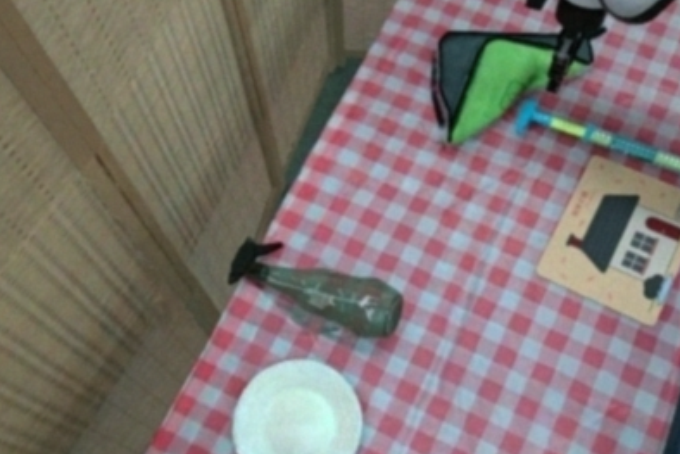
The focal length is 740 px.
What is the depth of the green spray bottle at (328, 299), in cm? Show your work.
Actual span ≈ 21.5 cm
Edges: (274, 289), (402, 314)
Apparent span = sqrt((402 - 274)^2 + (314 - 289)^2) = 130 px
Distance from the camera = focal length * actual span / apparent span = 740 * 21.5 / 130 = 122.4 cm
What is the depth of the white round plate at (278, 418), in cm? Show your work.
Actual span ≈ 20.1 cm
Edges: (232, 425), (362, 425)
Apparent span = 362 - 232 = 130 px
Distance from the camera = focal length * actual span / apparent span = 740 * 20.1 / 130 = 114.4 cm
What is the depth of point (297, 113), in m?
2.100
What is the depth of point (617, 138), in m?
1.285
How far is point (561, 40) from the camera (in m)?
1.127
